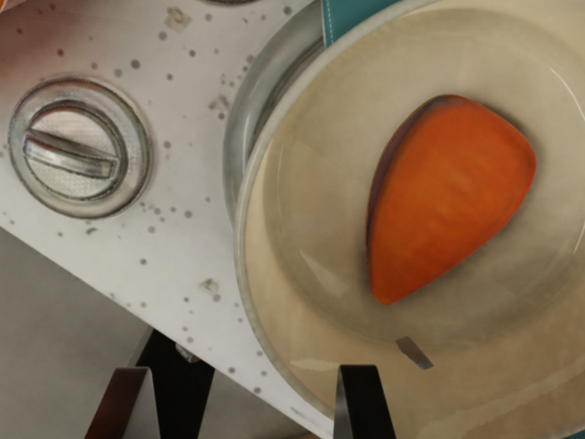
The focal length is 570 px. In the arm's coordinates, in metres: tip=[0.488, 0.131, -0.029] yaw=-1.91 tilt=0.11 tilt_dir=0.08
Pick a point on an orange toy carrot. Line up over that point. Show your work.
Orange toy carrot: pixel (451, 209)
Spot straight below the gripper: (258, 320)
Error right in the picture ≈ 0.056 m
Error up in the picture ≈ 0.021 m
Picture right, in the arm's axes = (cos(yaw), sin(yaw)) = (cos(-1.91), sin(-1.91)) = (-0.333, -0.943)
Picture up, in the arm's axes = (-sin(yaw), cos(yaw)) = (0.943, -0.333)
Move = error right × picture right + error up × picture up = 0.056 × (-0.333, -0.943) + 0.021 × (0.943, -0.333) = (0.001, -0.060) m
Goal = tip + move = (0.488, 0.131) + (0.001, -0.060) = (0.489, 0.071) m
Length of the move = √(0.001² + (-0.060)²) = 0.060 m
Lined up before moving (within 0.02 m)? 0.060 ≥ 0.02, so no
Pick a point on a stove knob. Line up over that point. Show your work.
Stove knob: pixel (83, 149)
Spot straight below the gripper: (258, 320)
Error right in the picture ≈ -0.066 m
Error up in the picture ≈ 0.033 m
Picture right, in the arm's axes = (cos(yaw), sin(yaw)) = (cos(-1.91), sin(-1.91)) = (-0.333, -0.943)
Picture up, in the arm's axes = (-sin(yaw), cos(yaw)) = (0.943, -0.333)
Move = error right × picture right + error up × picture up = -0.066 × (-0.333, -0.943) + 0.033 × (0.943, -0.333) = (0.053, 0.051) m
Goal = tip + move = (0.488, 0.131) + (0.053, 0.051) = (0.541, 0.182) m
Length of the move = √(0.053² + 0.051²) = 0.074 m
Lined up before moving (within 0.02 m)? 0.074 ≥ 0.02, so no
